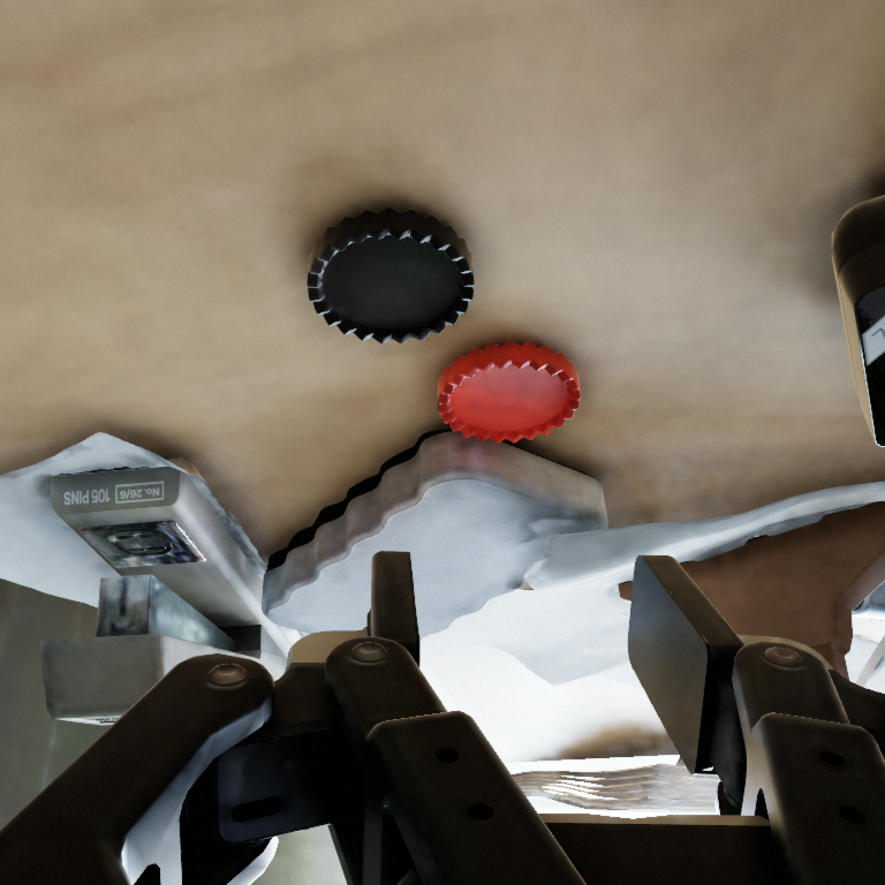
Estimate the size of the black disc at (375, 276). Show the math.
True size ≈ 3.2 cm
Edges: (306, 280), (473, 271)
Size in pixels = √((473 − 306)² + (280 − 271)²) = 167 px
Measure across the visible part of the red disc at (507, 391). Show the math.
True size ≈ 3.2 cm
Edges: (437, 400), (579, 383)
Size in pixels = √((579 − 437)² + (400 − 383)²) = 143 px
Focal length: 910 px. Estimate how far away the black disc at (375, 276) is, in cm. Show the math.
Depth = focal length × true size ÷ size in pixels = 910 × 3.2 ÷ 167 = 17.4 cm
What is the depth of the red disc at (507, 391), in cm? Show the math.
Depth = focal length × true size ÷ size in pixels = 910 × 3.2 ÷ 143 = 20.4 cm
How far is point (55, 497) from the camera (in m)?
0.24
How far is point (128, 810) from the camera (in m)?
0.09
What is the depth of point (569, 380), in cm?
20.0
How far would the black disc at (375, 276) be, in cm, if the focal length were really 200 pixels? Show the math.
Depth = focal length × true size ÷ size in pixels = 200 × 3.2 ÷ 167 = 3.8 cm
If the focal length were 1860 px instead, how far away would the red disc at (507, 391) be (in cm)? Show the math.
Depth = focal length × true size ÷ size in pixels = 1860 × 3.2 ÷ 143 = 41.6 cm
